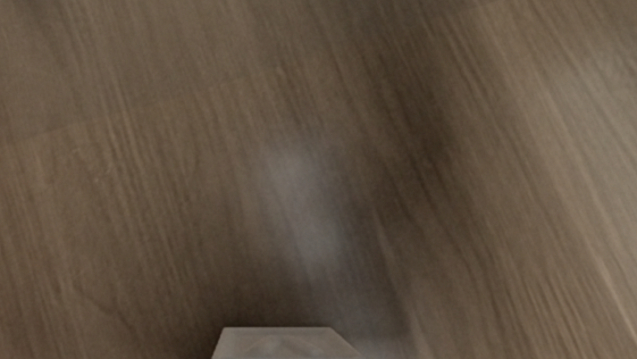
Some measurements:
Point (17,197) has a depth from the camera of 164 millimetres.
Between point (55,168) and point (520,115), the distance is 266 millimetres.
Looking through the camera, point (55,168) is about 172 millimetres away.
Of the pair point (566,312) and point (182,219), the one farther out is point (566,312).
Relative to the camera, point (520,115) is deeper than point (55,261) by 72 millimetres.
